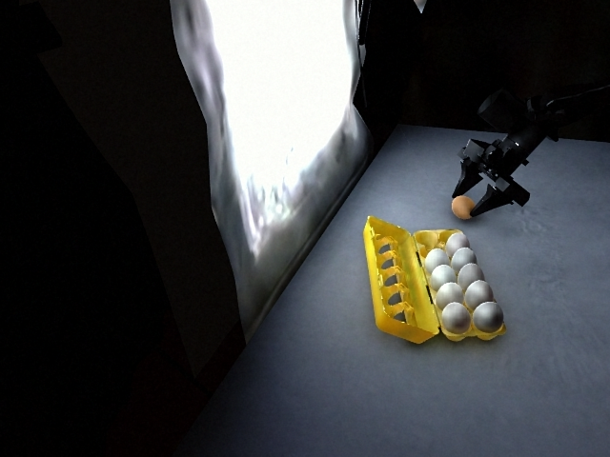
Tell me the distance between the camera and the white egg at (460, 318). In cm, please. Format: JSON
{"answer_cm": 65.9}

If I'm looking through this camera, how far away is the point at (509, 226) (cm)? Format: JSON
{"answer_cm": 92.1}

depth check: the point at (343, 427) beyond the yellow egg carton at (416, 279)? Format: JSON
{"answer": false}

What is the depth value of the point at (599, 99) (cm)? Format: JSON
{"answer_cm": 80.4}

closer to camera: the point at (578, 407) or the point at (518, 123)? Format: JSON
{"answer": "point at (578, 407)"}

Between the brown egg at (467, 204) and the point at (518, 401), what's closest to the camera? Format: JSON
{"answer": "point at (518, 401)"}

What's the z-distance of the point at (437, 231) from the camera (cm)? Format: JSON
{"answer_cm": 87.9}

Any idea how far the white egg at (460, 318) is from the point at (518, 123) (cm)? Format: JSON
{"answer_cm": 44.5}

